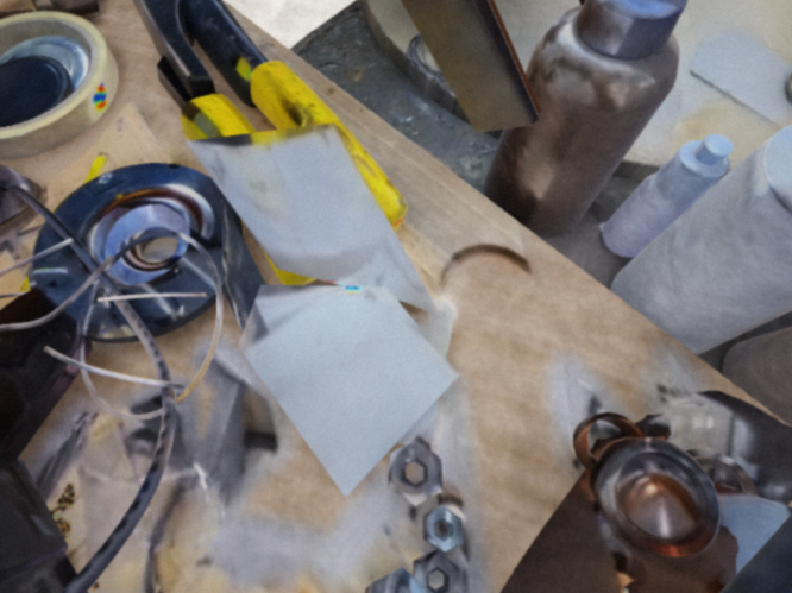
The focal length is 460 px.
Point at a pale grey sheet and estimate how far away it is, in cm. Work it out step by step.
Location: (308, 359)
Edges: (277, 285), (402, 436)
Size in pixels = √((402 − 277)² + (436 − 285)²) = 196 px
Physical size ≈ 7.0 cm
Distance from the camera = focal length × physical size ÷ size in pixels = 460 × 7.0 ÷ 196 = 16.4 cm
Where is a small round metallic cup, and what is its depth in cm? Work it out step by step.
Location: (657, 504)
Edges: (617, 526), (700, 465)
Size in pixels = √((700 − 617)² + (526 − 465)²) = 103 px
Physical size ≈ 3.4 cm
Distance from the camera = focal length × physical size ÷ size in pixels = 460 × 3.4 ÷ 103 = 15.2 cm
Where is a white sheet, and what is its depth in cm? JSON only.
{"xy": [758, 88], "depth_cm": 24.8}
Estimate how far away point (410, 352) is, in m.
0.168
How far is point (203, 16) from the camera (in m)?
0.238
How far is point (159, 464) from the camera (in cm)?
11.9
